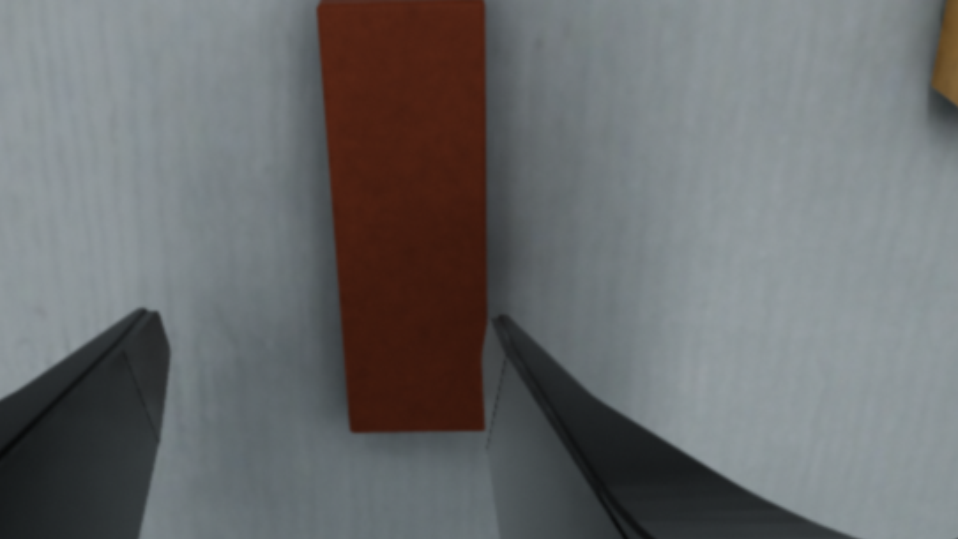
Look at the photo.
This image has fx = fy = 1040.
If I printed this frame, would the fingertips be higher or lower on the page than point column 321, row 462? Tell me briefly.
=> In the frame, the fingertips appear higher than point column 321, row 462.
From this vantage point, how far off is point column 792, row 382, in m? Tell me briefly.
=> Roughly 0.227 meters from the viewpoint.
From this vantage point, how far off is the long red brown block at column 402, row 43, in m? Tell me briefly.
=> Roughly 0.180 meters from the viewpoint.
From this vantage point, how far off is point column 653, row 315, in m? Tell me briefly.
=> Roughly 0.221 meters from the viewpoint.
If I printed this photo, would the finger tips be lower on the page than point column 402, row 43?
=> Yes.
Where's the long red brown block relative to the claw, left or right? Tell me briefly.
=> Hmm, right.
